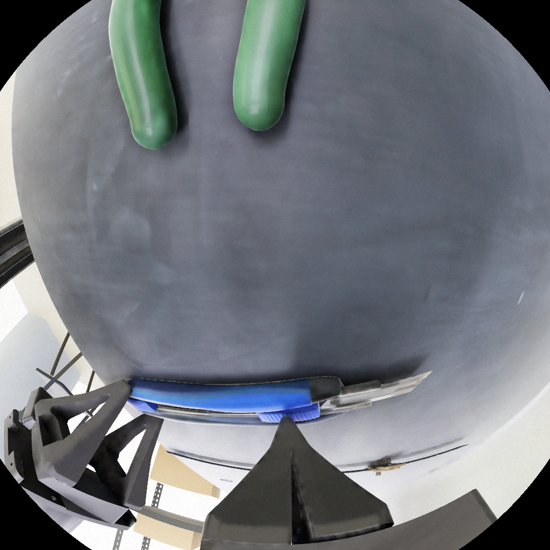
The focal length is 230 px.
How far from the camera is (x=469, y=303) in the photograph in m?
0.08

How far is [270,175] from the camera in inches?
2.39

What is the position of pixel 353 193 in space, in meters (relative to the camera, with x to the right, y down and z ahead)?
(0.023, -0.024, 0.062)

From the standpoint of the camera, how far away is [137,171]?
0.06 m

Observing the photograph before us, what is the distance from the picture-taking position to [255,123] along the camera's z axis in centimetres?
4.3

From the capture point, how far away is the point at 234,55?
42mm

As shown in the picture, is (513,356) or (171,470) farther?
(171,470)

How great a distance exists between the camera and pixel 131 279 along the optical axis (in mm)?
82

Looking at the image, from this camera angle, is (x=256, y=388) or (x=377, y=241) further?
(x=256, y=388)

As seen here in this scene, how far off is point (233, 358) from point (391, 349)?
0.248 ft

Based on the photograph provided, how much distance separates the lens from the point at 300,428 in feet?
0.47

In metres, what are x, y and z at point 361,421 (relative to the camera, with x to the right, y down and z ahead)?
(0.065, 0.110, 0.138)

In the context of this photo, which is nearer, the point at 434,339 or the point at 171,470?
the point at 434,339

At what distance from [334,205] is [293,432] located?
89mm

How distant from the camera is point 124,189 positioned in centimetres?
6.3

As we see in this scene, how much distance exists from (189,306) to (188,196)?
4.4 centimetres

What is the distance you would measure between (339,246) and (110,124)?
0.09 metres
